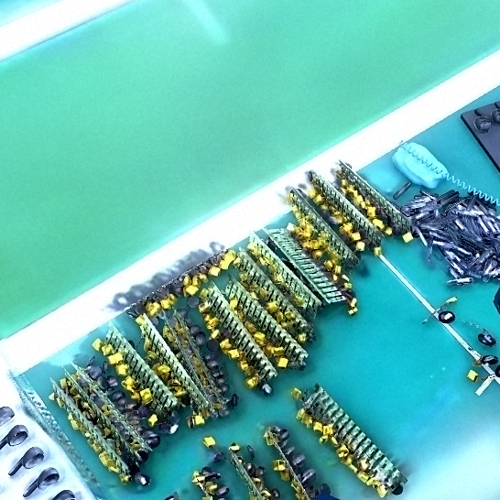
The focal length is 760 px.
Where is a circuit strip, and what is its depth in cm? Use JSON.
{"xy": [175, 284], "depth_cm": 80.6}
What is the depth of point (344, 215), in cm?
86.0
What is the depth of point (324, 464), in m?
0.72
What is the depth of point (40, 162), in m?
0.92
